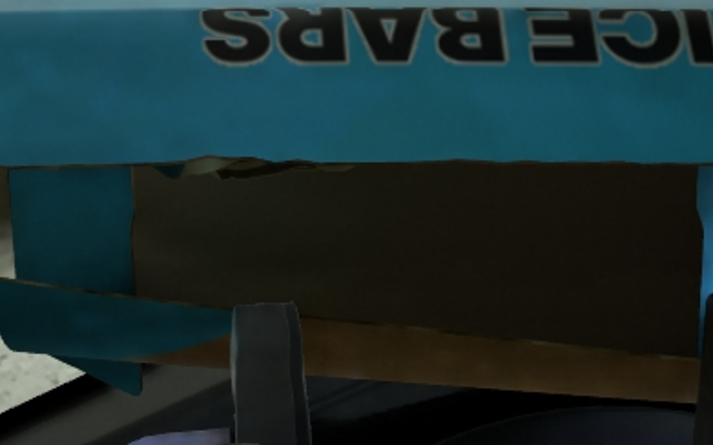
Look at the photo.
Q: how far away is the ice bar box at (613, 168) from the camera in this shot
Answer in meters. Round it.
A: 0.35 meters
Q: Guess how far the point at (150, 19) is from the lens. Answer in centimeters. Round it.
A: 20 centimeters
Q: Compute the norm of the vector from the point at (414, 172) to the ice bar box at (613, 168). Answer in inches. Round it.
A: 2 inches
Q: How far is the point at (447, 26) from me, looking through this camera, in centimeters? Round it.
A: 20 centimeters
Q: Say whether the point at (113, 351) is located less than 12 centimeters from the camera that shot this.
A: no
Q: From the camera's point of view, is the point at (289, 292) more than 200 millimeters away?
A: yes
